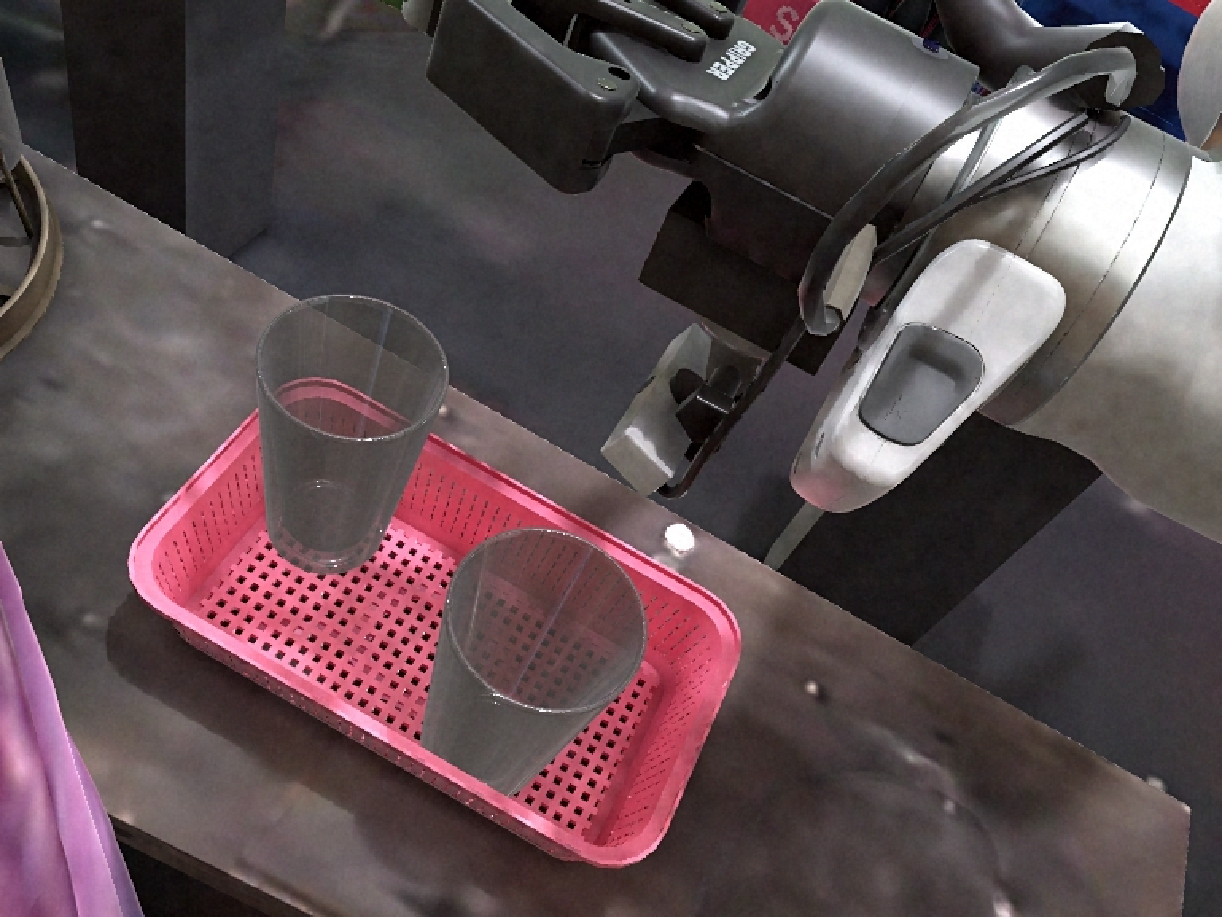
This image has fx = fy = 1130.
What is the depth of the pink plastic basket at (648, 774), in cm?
49.6
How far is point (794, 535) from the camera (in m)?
1.063
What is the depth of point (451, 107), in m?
1.497
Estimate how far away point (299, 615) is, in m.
0.503
